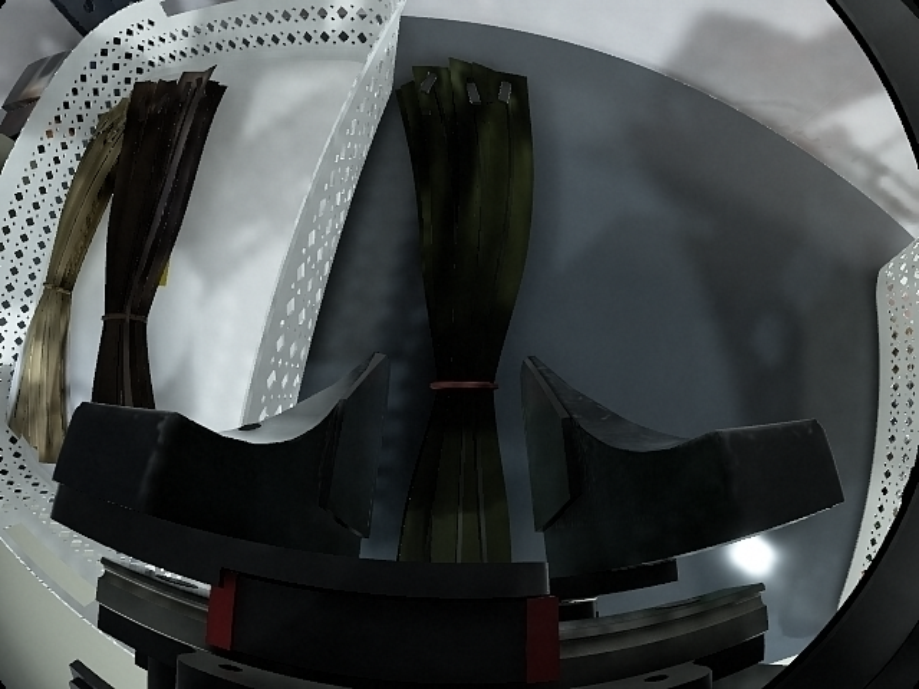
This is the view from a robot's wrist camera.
Can you confirm the surface at [411, 316] lies to the right of the end effector?
no
Side offset from my fingertips to the surface at [725, 46]? In m, please.
right: 0.167 m
How far do I need to slide sideways to line up with the surface at [783, 224]? In m, please.
right: 0.203 m
Would the gripper still be short of the surface at [725, 46] after advancing 0.08 m in the direction it points?
yes
If we only count the gripper's forward direction, how far is the surface at [783, 224] from the fingertips? In m, please.
0.085 m
